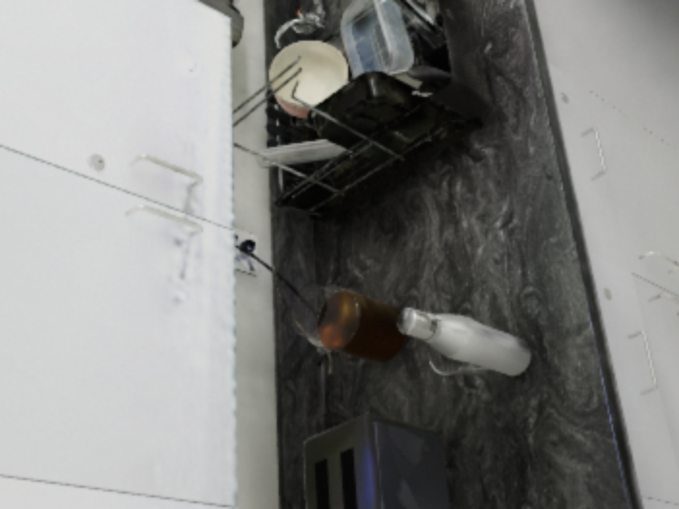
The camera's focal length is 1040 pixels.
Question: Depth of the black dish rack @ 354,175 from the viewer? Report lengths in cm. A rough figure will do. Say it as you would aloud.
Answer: Two hundred two centimetres

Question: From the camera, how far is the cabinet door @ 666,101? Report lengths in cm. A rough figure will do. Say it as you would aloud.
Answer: Two hundred twenty-six centimetres

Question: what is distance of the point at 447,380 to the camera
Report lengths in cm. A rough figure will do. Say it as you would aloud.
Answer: One hundred seventy-seven centimetres

